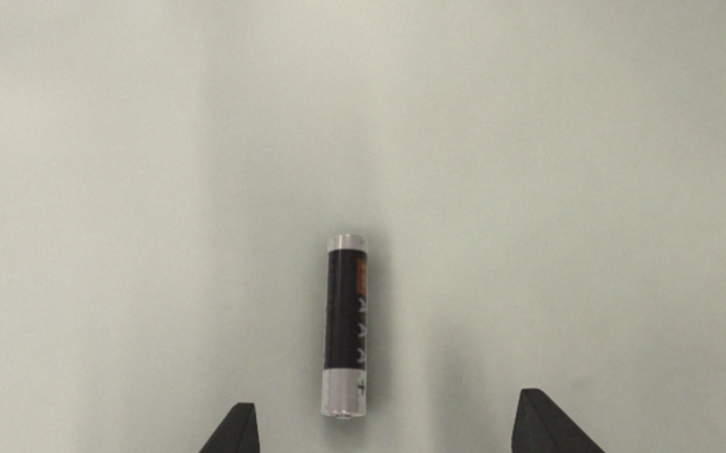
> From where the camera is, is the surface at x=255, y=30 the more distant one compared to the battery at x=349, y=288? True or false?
true
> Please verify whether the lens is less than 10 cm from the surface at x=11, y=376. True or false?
false
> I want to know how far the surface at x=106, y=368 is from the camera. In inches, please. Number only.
6
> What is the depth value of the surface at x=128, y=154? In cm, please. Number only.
18
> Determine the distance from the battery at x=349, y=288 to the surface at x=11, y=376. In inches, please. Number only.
3
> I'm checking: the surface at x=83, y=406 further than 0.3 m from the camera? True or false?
false
